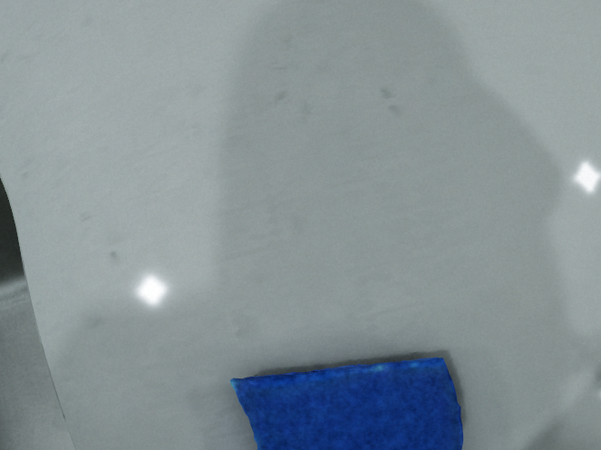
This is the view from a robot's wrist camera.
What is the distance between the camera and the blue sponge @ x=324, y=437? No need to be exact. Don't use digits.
Eleven centimetres.
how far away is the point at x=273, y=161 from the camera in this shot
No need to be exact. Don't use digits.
Fifteen centimetres.
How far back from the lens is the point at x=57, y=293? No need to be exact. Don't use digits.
Fourteen centimetres.
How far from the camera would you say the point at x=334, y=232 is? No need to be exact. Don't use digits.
Fourteen centimetres.
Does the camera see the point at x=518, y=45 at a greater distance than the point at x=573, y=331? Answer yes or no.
Yes.
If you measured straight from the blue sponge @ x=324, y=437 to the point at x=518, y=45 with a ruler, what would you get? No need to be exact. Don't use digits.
Eighteen centimetres.
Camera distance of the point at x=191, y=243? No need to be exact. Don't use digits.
Fourteen centimetres.
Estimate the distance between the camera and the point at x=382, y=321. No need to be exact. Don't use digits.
Fourteen centimetres.
